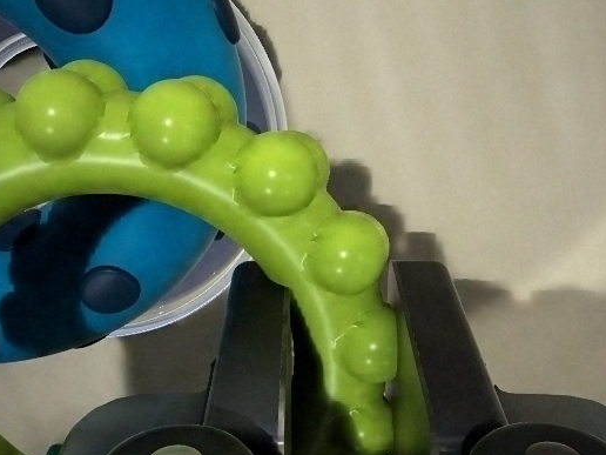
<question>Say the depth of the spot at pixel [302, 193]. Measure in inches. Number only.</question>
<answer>3.4</answer>
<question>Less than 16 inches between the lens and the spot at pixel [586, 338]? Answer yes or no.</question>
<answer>Yes.</answer>
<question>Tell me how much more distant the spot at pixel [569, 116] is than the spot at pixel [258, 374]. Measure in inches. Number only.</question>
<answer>4.0</answer>
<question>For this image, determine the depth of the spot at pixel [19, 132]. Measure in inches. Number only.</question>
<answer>3.3</answer>
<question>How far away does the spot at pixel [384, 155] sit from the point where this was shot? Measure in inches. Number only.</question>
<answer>7.1</answer>
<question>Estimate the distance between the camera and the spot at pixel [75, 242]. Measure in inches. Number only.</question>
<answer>5.4</answer>
